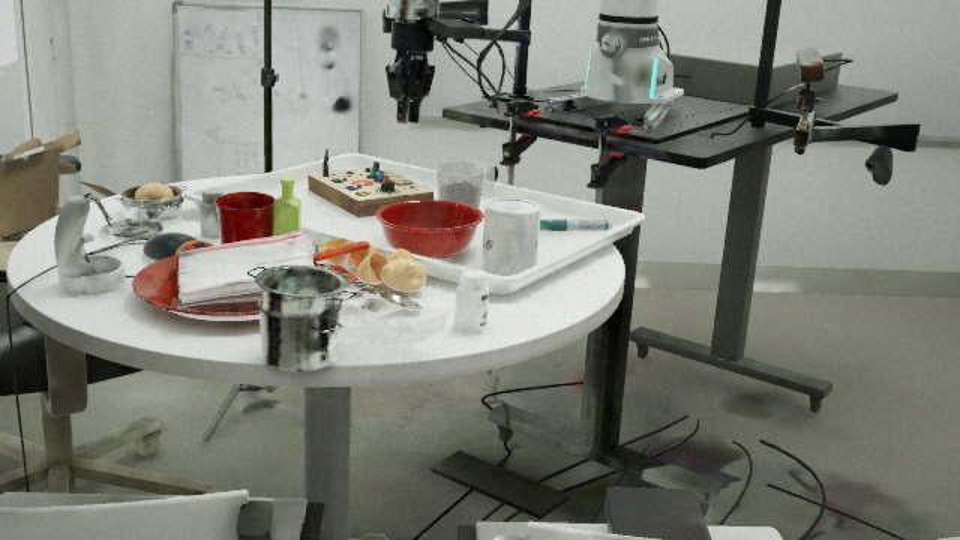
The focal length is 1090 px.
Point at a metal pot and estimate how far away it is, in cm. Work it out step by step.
Position in the image: (302, 297)
Endpoints: (261, 291), (352, 291)
Apparent size = 352 - 261 = 91 px
Real size ≈ 10.3 cm
Depth = focal length × real size / apparent size = 1090 × 10.3 / 91 = 123.4 cm
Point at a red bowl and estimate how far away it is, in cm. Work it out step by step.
Position in the image: (396, 222)
Endpoints: (382, 229), (476, 229)
Apparent size = 476 - 382 = 94 px
Real size ≈ 14.0 cm
Depth = focal length × real size / apparent size = 1090 × 14.0 / 94 = 162.3 cm
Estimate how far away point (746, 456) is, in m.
2.642
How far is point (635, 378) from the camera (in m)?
3.044
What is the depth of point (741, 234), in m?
2.865
